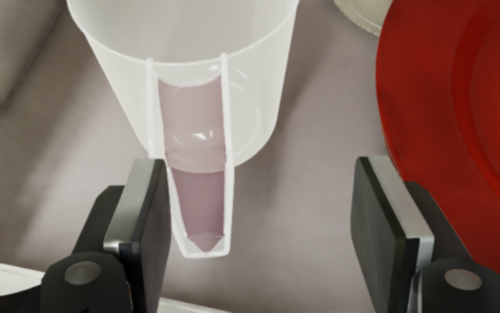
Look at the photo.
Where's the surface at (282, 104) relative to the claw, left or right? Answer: From what I can see, right.
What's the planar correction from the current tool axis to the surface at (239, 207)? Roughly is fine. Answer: Move 0.01 m left and 0.06 m down to align with the surface at (239, 207).
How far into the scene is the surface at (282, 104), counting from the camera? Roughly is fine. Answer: I'd estimate 0.27 m.
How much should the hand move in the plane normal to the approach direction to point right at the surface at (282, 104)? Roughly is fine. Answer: The alignment correction needed for the surface at (282, 104) in the gripper's own frame is 0.01 m right and 0.03 m down.
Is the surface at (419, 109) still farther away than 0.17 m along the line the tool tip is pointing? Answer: no
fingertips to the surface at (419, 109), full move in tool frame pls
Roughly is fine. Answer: Measured from the fingertips in gripper coordinates, the surface at (419, 109) lies 0.07 m right, 0.02 m down and 0.11 m forward.
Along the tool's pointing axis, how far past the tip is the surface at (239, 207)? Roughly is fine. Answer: 0.10 m in the pointing direction.
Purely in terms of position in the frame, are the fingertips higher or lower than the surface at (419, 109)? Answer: In the frame, the fingertips appear lower than the surface at (419, 109).
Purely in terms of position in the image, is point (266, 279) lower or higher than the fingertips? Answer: In the image, point (266, 279) appears lower than the fingertips.
